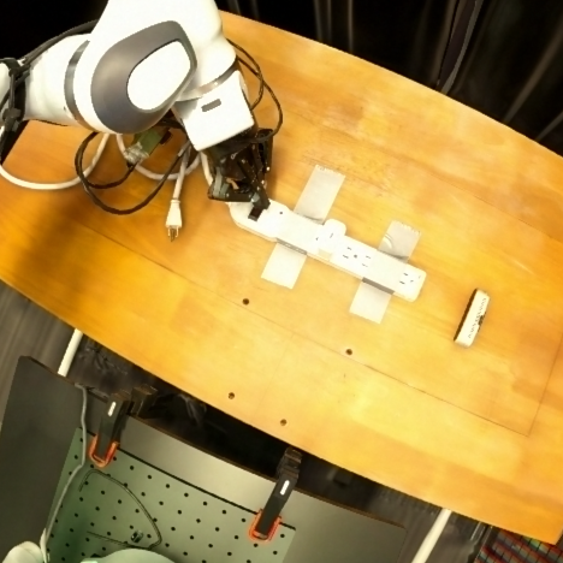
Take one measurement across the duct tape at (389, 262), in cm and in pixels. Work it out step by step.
Real size: about 15.0 cm
Opposite edges: (363, 317), (407, 225)
Size in pixels = sqrt((407 - 363)^2 + (317 - 225)^2) = 102 px
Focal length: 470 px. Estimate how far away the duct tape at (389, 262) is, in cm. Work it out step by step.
Depth = focal length * real size / size in pixels = 470 * 15.0 / 102 = 69.1 cm
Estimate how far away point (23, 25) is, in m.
0.58
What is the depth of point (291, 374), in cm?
62.7
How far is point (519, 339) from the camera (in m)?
0.66
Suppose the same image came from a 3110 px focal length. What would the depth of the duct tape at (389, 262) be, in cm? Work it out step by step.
Depth = focal length * real size / size in pixels = 3110 * 15.0 / 102 = 457.4 cm
